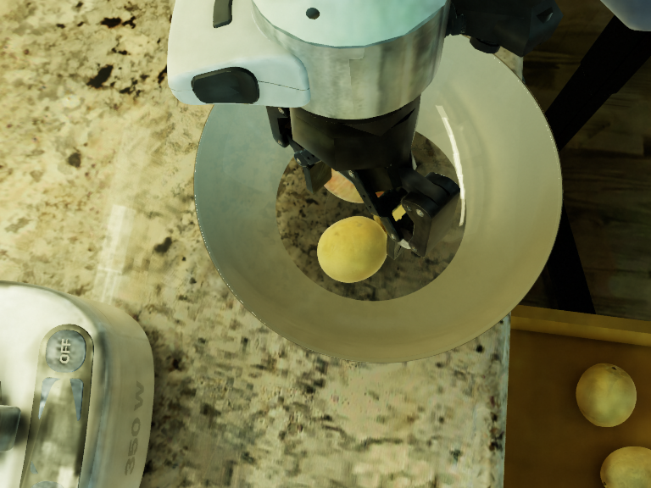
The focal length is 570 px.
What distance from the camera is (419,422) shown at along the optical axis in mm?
501

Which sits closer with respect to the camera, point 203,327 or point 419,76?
point 419,76

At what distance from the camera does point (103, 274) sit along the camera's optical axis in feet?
1.764

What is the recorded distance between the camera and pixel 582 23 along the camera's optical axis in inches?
65.19

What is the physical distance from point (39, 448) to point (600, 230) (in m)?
1.450

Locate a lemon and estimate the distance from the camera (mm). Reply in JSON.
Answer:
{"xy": [359, 235], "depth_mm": 475}

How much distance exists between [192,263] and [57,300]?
0.498ft

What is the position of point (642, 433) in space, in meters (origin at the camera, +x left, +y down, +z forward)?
(-0.365, 0.218, 0.655)

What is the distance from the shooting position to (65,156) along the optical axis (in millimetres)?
569

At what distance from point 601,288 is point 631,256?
0.398ft

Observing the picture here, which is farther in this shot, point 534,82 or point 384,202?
point 534,82

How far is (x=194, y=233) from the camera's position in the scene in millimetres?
548

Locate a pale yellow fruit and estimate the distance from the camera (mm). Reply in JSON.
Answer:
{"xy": [603, 400], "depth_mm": 609}

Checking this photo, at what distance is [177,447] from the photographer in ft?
1.631

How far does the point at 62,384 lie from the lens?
38.8 centimetres

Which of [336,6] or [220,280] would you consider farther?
[220,280]

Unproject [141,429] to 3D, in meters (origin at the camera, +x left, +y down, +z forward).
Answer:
(0.146, 0.148, 0.455)

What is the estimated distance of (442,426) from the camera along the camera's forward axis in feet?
1.642

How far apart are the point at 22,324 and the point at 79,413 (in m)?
0.075
